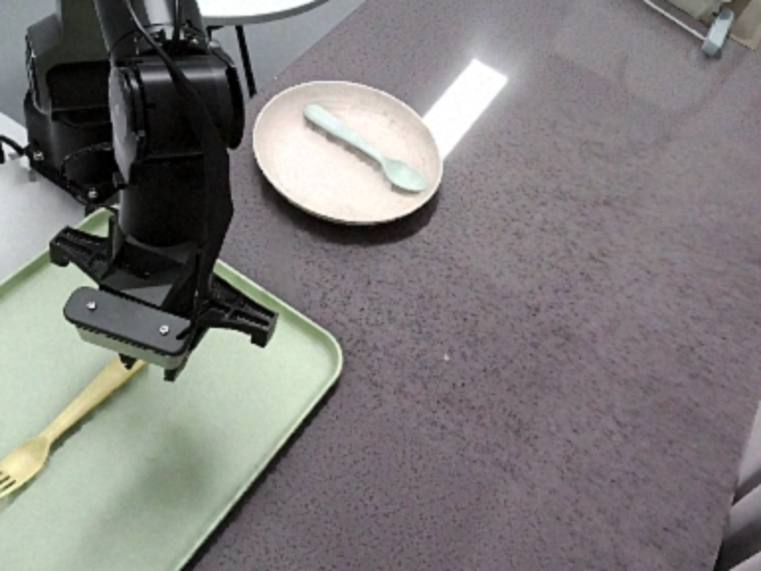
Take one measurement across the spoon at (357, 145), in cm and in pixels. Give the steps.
Physical size ~ 15.6 cm
Opposite edges: (302, 110), (424, 189)
Apparent size = sqrt((424 - 302)**2 + (189 - 110)**2) = 145 px
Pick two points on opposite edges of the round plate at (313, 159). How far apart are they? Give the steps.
Physical size ~ 19.3 cm
Opposite edges: (255, 153), (440, 153)
Apparent size = 440 - 255 = 185 px
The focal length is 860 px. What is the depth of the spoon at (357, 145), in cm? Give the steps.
Distance from the camera = focal length * physical size / apparent size = 860 * 15.6 / 145 = 92.5 cm
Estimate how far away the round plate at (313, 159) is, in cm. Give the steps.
Distance from the camera = focal length * physical size / apparent size = 860 * 19.3 / 185 = 89.7 cm
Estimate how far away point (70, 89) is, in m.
0.78
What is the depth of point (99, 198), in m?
0.89
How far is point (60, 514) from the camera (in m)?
0.61
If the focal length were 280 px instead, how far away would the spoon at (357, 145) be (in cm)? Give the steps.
Distance from the camera = focal length * physical size / apparent size = 280 * 15.6 / 145 = 30.1 cm
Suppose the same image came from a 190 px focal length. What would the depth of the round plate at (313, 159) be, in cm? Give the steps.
Distance from the camera = focal length * physical size / apparent size = 190 * 19.3 / 185 = 19.8 cm
